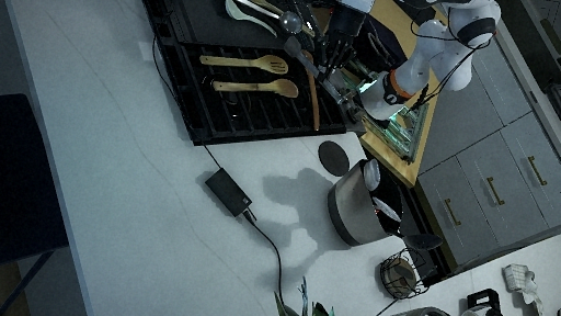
The actual length of the black power adapter at 220,180 is close to 0.4 feet.
The black power adapter at 220,180 measures 0.2 feet across.
Looking at the black power adapter at 220,180 and the brown wooden spoon at 316,114, the camera sits closer to the black power adapter.
